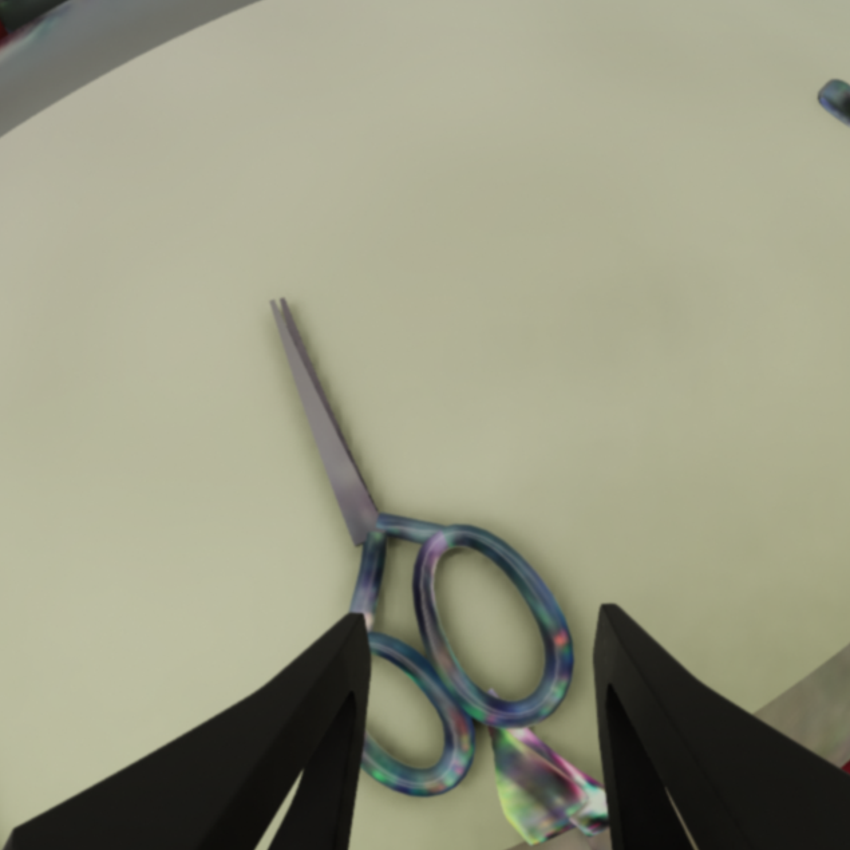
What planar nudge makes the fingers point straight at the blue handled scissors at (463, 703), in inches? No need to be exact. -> left 0 inches, down 3 inches
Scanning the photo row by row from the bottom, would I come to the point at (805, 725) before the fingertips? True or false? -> true
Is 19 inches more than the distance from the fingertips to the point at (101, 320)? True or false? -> true
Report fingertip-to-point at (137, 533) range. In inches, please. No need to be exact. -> 6 inches
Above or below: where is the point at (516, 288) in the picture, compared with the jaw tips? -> above
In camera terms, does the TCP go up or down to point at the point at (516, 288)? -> up
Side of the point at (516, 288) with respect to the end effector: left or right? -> right
